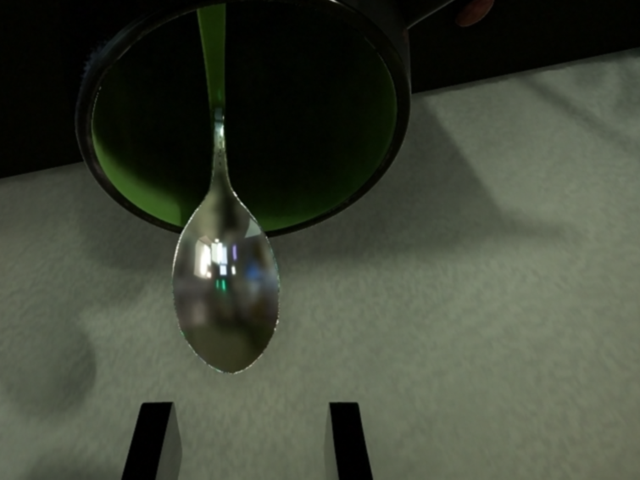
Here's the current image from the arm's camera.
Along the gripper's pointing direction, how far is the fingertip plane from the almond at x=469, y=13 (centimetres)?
~16.5 centimetres.
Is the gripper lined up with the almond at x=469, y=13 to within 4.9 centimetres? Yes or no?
No.
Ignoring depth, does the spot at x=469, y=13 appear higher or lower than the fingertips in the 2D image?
Higher.
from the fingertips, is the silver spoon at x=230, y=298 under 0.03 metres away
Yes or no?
No.
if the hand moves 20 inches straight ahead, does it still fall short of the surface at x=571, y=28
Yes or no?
No.
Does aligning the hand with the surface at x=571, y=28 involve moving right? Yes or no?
Yes.
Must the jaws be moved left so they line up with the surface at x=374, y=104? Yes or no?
No.
